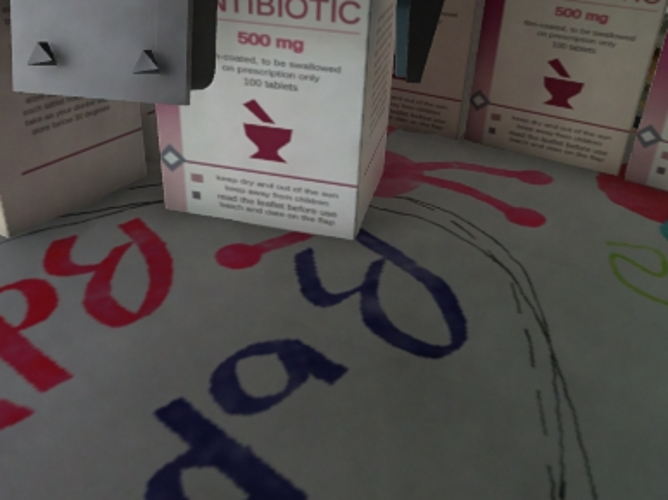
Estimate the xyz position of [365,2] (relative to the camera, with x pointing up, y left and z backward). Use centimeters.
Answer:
(6.8, -0.9, -16.0)

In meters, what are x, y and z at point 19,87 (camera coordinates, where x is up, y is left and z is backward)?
(0.025, 0.047, -0.090)

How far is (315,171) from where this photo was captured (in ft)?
0.628

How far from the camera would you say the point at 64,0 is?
85 millimetres

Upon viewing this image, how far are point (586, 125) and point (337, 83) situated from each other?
0.426 ft

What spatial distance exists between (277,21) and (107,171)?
8.9cm

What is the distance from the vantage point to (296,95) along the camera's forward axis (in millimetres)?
179

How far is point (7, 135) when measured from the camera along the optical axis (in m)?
0.180

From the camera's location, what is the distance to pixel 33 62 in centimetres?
8.6

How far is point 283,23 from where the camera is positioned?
0.168 meters

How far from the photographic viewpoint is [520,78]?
25.3cm

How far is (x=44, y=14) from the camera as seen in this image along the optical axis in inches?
3.38

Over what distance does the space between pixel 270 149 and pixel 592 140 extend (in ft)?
0.473

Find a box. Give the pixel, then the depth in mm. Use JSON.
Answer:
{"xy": [561, 85], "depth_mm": 246}
